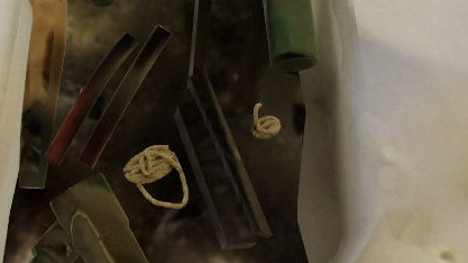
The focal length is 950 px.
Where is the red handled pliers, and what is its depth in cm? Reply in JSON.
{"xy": [147, 56], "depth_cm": 69.5}
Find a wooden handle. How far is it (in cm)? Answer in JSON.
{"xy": [43, 48], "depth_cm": 68.2}
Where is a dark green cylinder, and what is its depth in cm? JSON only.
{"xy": [301, 50], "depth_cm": 69.2}
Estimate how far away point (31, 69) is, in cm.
68.0
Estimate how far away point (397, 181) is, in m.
0.637
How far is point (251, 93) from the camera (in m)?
0.716
